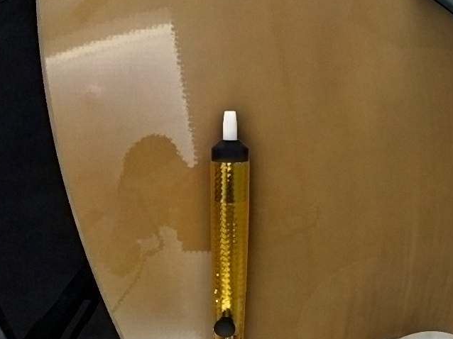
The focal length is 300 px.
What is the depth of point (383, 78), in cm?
14.1
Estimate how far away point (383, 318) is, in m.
0.173
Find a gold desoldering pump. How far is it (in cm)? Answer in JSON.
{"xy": [228, 224], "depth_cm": 13.7}
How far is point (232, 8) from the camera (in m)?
0.135
